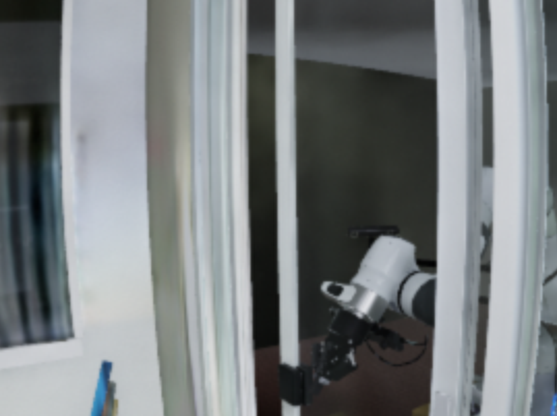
Estimate the distance between the camera and point [104, 131]. Use centimetres. Say it as you would aloud.
one hundred sixty-six centimetres

How far from the camera would you say point [210, 135] is? Use centimetres. Say it as you would aloud.
one hundred thirty-eight centimetres

Determine whether point [208, 25] or point [54, 406] is closer to the camera.
point [208, 25]

What's the camera depth reading for point [104, 52]? Use centimetres. Say it as you would aloud.
one hundred sixty-four centimetres

What's the depth of point [183, 189] in this frame? Use centimetres. Say it as you would aloud.
one hundred forty-six centimetres

